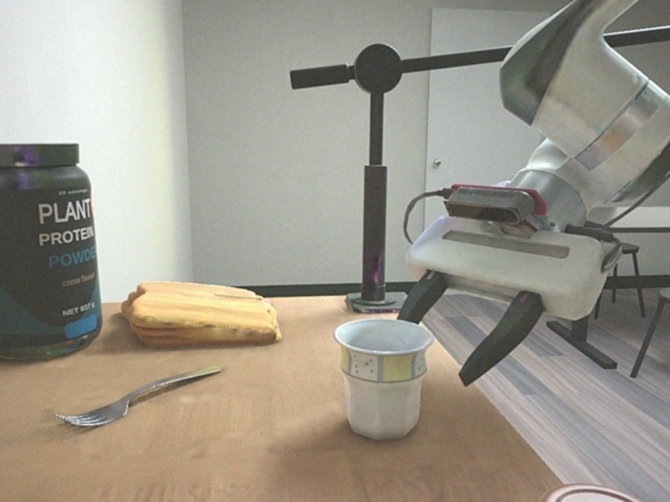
Question: which is nearer, the white patterned cup @ 377,368 or the yellow ridged block @ 195,325
Answer: I'd say the white patterned cup.

Question: What distance is the silver fork @ 114,414 from the camera at?
Answer: Maybe 0.522 m.

Question: Along the viewing direction, how far away is pixel 252,475?
Answer: Somewhere near 0.434 m.

Question: How much farther away does pixel 276,391 sit than pixel 356,419?
Answer: Just about 0.085 m.

Question: Work out whether pixel 127,242 or pixel 84,34 is the more distant one.
Answer: Pixel 127,242 lies farther out.

Question: What's the length of the vector from the silver fork @ 114,414 to the yellow ridged block @ 195,325?
Answer: Somewhere around 0.181 m.

